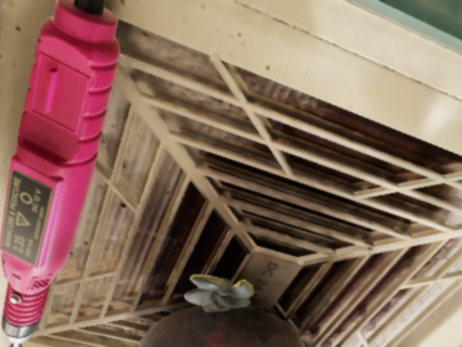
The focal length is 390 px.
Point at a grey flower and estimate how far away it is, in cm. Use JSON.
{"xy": [210, 291], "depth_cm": 15.3}
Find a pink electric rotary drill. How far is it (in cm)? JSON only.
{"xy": [56, 98], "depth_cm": 9.7}
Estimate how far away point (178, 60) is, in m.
0.12
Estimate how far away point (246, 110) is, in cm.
11.8
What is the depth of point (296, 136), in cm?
13.3
